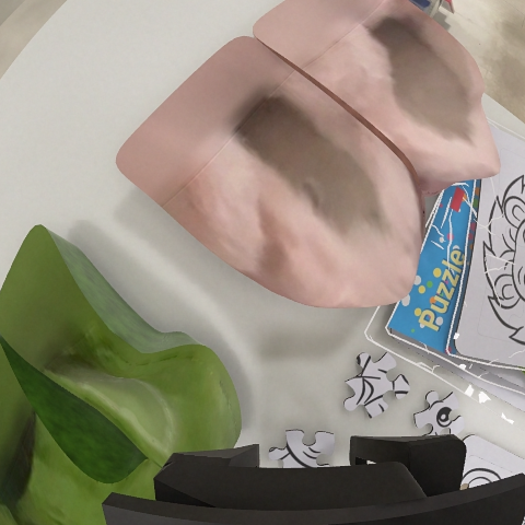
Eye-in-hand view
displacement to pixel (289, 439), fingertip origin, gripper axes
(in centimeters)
left: 0.8 / up: 0.2 / forward: 1.4

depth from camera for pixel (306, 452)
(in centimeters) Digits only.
16.7

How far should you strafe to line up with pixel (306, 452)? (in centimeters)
right: 0.2

